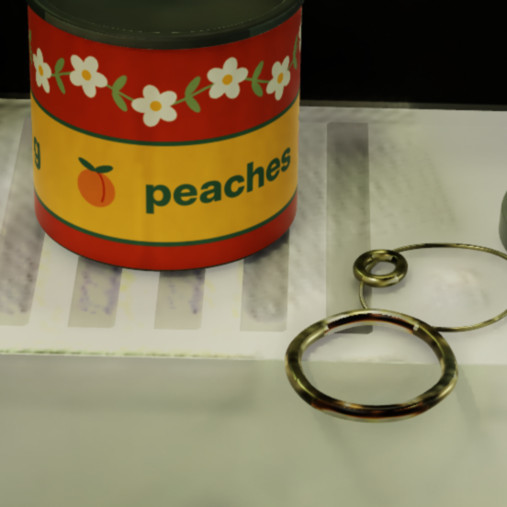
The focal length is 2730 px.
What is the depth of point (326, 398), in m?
0.553
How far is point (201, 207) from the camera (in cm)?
59.3
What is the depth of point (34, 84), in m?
0.598
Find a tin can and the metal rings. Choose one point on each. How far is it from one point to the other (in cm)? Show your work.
Tin can: at (210, 141), depth ≈ 58.6 cm
Metal rings: at (391, 280), depth ≈ 59.6 cm
Offset in the image plane ≈ 4.9 cm
Depth offset = 59.6 - 58.6 = 1.0 cm
Distance = sqrt(offset in the image plane^2 + depth offset^2) = sqrt(4.9^2 + 1.0^2) = 5.0 cm
